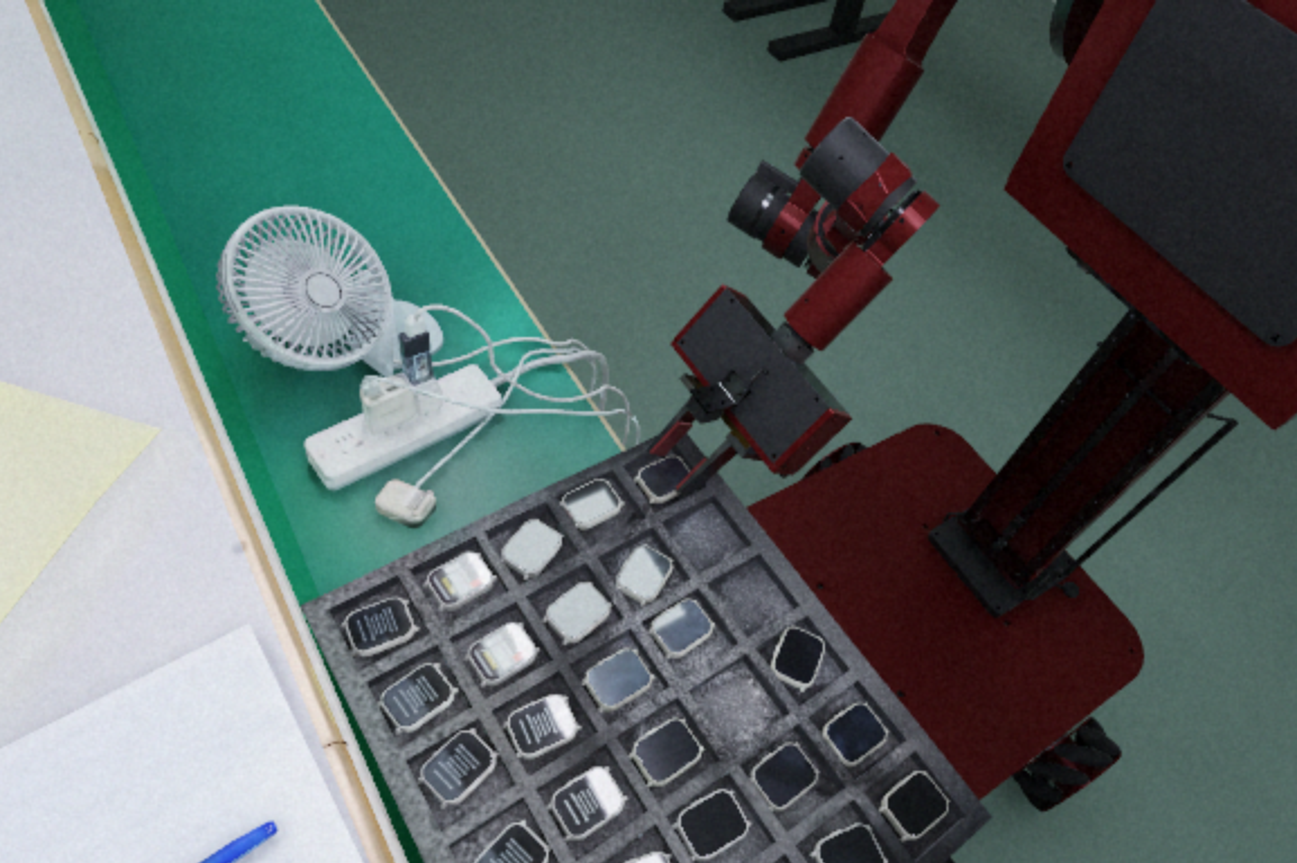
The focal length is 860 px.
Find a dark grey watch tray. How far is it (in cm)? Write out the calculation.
Location: (742, 646)
Opposite edges: (414, 842), (844, 634)
Size in the image = √((844 - 414)² + (842 - 634)²) = 478 px
Real size ≈ 36.7 cm
Depth = focal length × real size / size in the image = 860 × 36.7 / 478 = 66.0 cm
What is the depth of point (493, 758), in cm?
63.4
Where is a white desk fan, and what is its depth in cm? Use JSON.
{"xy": [295, 293], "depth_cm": 82.1}
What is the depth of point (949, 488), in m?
1.481
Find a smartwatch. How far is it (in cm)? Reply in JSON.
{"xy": [657, 482], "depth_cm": 79.7}
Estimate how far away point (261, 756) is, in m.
0.435
